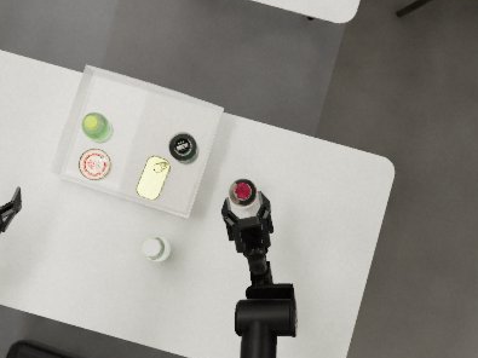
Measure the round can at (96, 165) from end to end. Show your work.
Actual size ≈ 7.8 cm
Opposite edges: (78, 165), (112, 165)
Size in pixels = 112 − 78 = 34 px
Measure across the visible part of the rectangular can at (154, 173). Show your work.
Actual size ≈ 10.2 cm
Opposite edges: (145, 198), (161, 157)
Size in pixels = √((161 − 145)² + (198 − 157)²) = 44 px
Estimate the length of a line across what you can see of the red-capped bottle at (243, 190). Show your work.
Actual size ≈ 6.9 cm
Opposite edges: (243, 177), (243, 208)
Size in pixels = 208 − 177 = 31 px
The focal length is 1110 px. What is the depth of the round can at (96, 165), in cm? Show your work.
Distance = focal length × actual size / size in pixels = 1110 × 7.8 / 34 = 254.6 cm
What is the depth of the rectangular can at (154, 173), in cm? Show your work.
Distance = focal length × actual size / size in pixels = 1110 × 10.2 / 44 = 257.3 cm
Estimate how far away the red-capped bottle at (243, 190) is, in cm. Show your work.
Distance = focal length × actual size / size in pixels = 1110 × 6.9 / 31 = 247.1 cm
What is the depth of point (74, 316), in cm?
257.9
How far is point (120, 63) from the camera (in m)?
3.442
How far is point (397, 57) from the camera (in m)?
3.458
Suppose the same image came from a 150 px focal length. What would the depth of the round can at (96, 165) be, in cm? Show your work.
Distance = focal length × actual size / size in pixels = 150 × 7.8 / 34 = 34.4 cm
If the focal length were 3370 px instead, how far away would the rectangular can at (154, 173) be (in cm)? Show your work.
Distance = focal length × actual size / size in pixels = 3370 × 10.2 / 44 = 781.2 cm
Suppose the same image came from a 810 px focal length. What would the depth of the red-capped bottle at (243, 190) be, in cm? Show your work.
Distance = focal length × actual size / size in pixels = 810 × 6.9 / 31 = 180.3 cm
